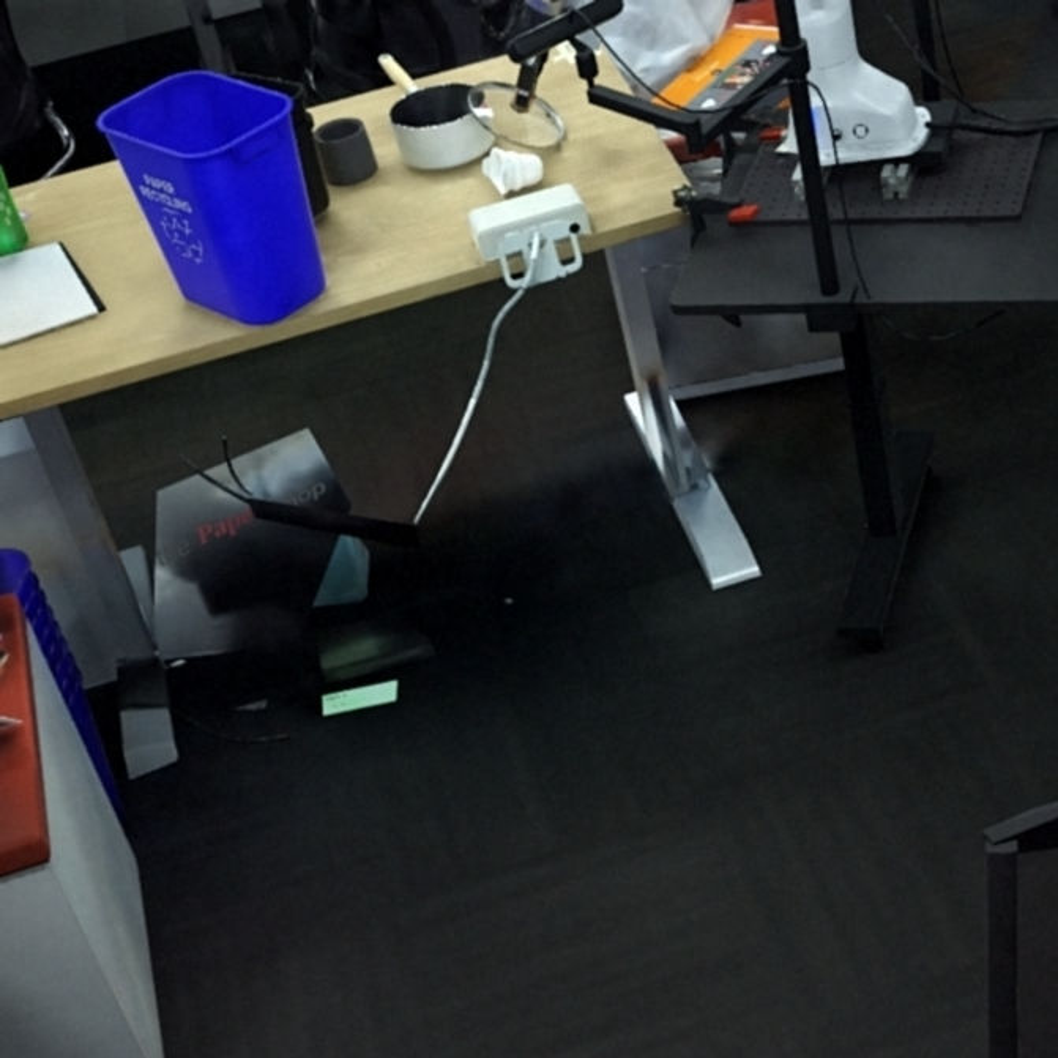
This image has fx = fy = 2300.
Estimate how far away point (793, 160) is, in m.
3.66
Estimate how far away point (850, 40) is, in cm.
345.9
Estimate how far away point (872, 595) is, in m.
3.81
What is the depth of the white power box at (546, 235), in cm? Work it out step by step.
True size ≈ 17.3 cm
Edges: (481, 254), (589, 223)
Apparent size = sqrt((589 - 481)^2 + (254 - 223)^2) = 112 px
Depth = focal length * true size / apparent size = 2300 * 17.3 / 112 = 355.3 cm
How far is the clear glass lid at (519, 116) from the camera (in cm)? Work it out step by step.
True size ≈ 16.7 cm
Edges: (468, 98), (564, 133)
Apparent size = sqrt((564 - 468)^2 + (133 - 98)^2) = 102 px
Depth = focal length * true size / apparent size = 2300 * 16.7 / 102 = 376.6 cm
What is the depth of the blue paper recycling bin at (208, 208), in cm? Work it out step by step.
True size ≈ 40.7 cm
Edges: (175, 75), (294, 311)
Apparent size = sqrt((294 - 175)^2 + (311 - 75)^2) = 264 px
Depth = focal length * true size / apparent size = 2300 * 40.7 / 264 = 354.6 cm
